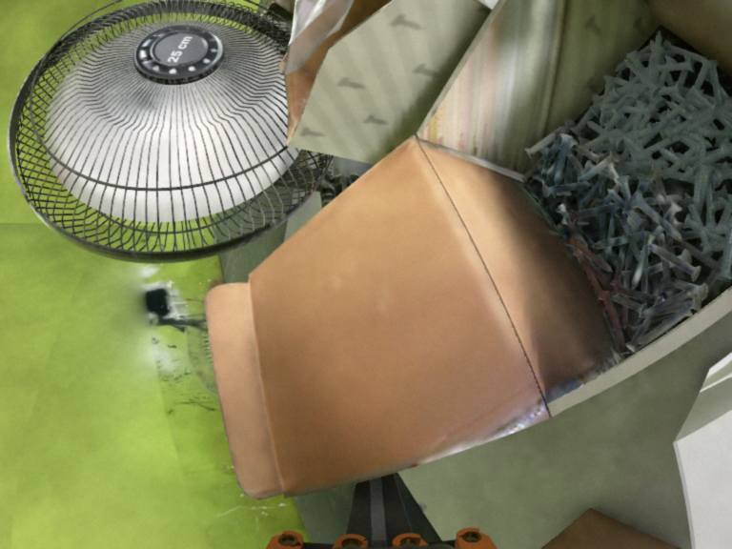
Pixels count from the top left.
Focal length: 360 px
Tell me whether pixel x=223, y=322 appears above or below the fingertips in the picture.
above
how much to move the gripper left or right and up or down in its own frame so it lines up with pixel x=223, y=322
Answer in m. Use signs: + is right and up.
(-0.081, 0.075)
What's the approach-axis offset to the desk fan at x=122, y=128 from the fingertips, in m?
0.052
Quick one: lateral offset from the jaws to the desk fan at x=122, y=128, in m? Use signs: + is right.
-0.193
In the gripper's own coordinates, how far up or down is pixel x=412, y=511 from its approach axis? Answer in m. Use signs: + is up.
-0.124
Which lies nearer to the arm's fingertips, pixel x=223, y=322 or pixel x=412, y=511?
pixel x=223, y=322
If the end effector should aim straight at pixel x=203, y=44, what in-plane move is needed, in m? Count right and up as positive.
(-0.131, 0.281)
